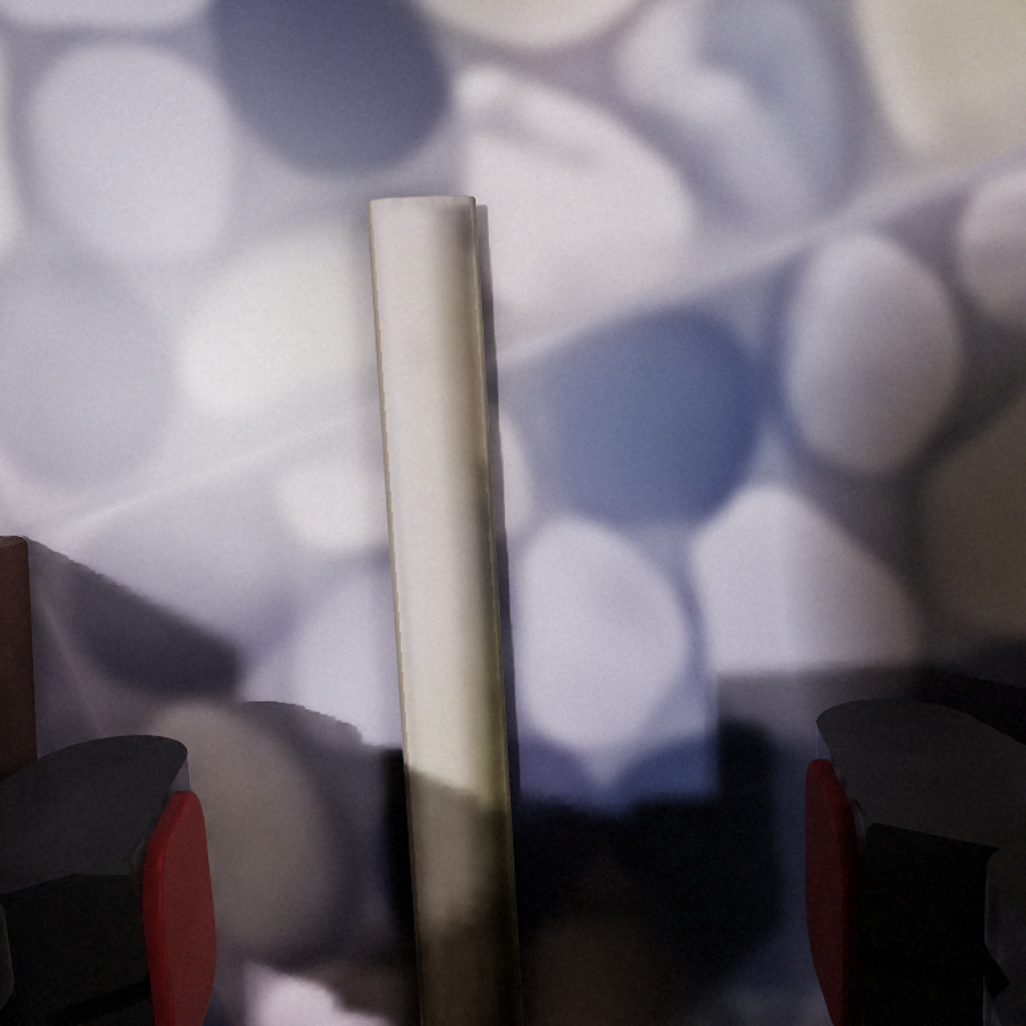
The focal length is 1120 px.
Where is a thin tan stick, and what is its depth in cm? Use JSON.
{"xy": [448, 692], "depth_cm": 20.6}
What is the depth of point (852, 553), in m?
0.213
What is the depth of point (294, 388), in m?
0.211
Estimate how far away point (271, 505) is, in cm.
21.3
